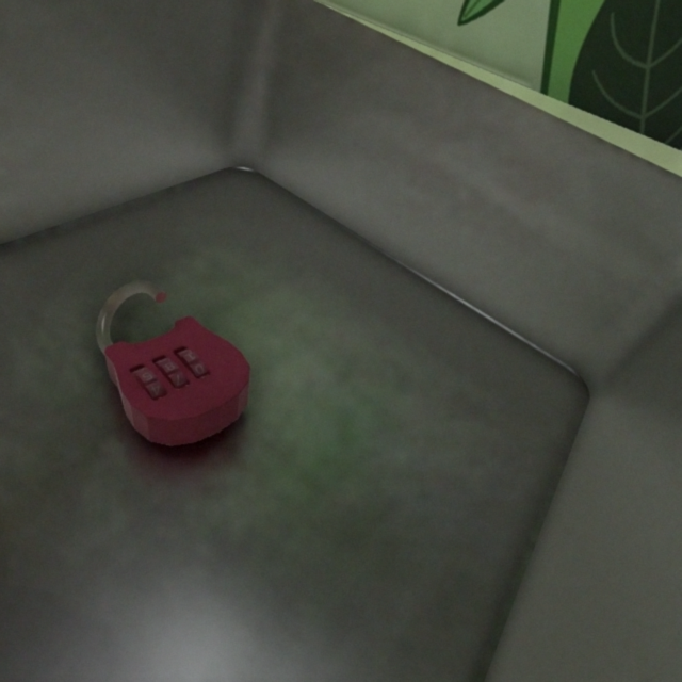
In the actual world, the surface at column 610, row 599 is how far from the pink combination padlock at column 165, row 401? Use cm. Tell me briefly. Around 9.4 centimetres, point to point.
The surface at column 254, row 190 is it farther from camera than the pink combination padlock at column 165, row 401? True or false? True.
How much depth separates the surface at column 552, row 662 from the surface at column 150, row 47? Use cm. Tell me briefly. About 7.1 centimetres further away.
Can you tell how far the surface at column 610, row 599 is from the camera? Use cm. Tell me briefly. It's 7.5 centimetres away.
Compute the depth of the surface at column 211, row 529 in camera coordinates. Use cm. Tell me briefly. 10.6 centimetres or so.
Work out how far the surface at column 100, row 677 is from the camera's viewpoint. Use cm. Tell me briefly. The surface at column 100, row 677 sits about 8.5 centimetres away.
What distance is there between the surface at column 432, row 148 and the surface at column 150, row 47? Use cm. Tell me briefly. My estimate is 9.6 centimetres.
Work out how far the surface at column 432, row 148 is from the camera's viewpoint. Use cm. Tell me briefly. Estimated at 16.4 centimetres.
